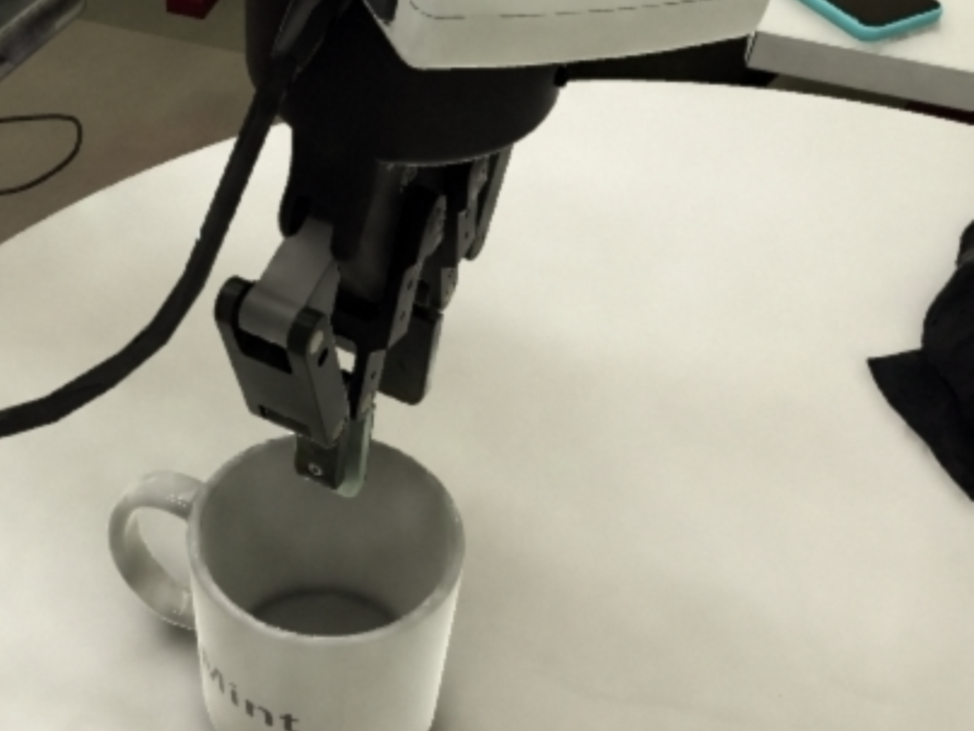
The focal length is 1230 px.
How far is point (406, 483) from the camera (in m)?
0.40
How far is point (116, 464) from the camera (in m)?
0.51
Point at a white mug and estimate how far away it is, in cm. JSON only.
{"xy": [317, 570], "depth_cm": 45.5}
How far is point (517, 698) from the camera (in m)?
0.45
